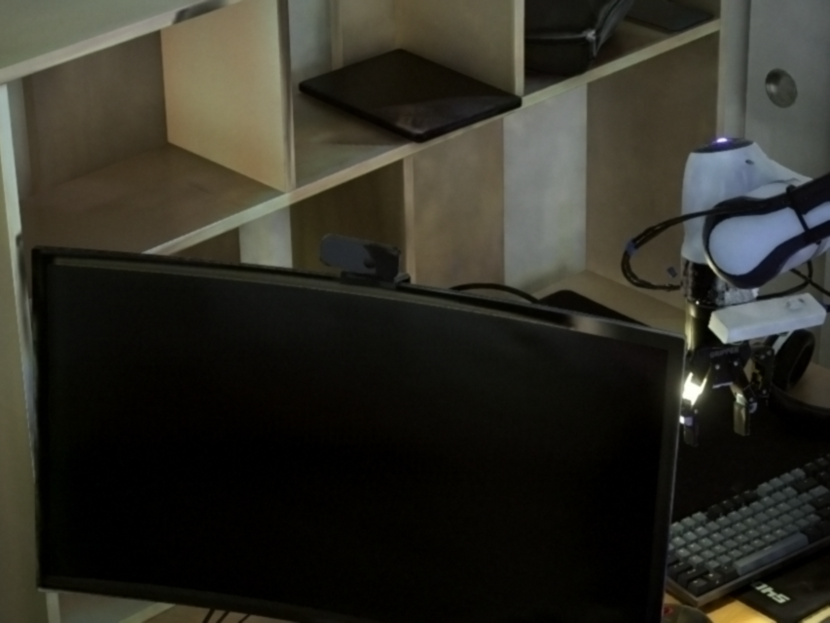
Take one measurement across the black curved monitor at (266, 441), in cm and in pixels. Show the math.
Actual span ≈ 72.5 cm
Endpoints: (34, 420), (675, 479)
Apparent span = √((675 − 34)² + (479 − 420)²) = 644 px
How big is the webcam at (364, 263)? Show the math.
Actual span ≈ 9.0 cm
Endpoints: (319, 255), (400, 270)
Apparent span = √((400 − 319)² + (270 − 255)²) = 82 px
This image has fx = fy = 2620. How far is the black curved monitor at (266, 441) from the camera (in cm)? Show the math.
Depth = focal length × actual span / apparent span = 2620 × 72.5 / 644 = 295.0 cm
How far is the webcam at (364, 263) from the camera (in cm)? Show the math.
Depth = focal length × actual span / apparent span = 2620 × 9.0 / 82 = 287.6 cm
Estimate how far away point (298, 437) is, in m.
2.90
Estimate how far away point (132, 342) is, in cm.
290.0
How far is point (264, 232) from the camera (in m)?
3.54
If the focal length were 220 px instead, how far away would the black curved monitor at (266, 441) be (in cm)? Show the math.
Depth = focal length × actual span / apparent span = 220 × 72.5 / 644 = 24.8 cm
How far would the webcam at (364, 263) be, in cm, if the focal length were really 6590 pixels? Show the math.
Depth = focal length × actual span / apparent span = 6590 × 9.0 / 82 = 723.3 cm
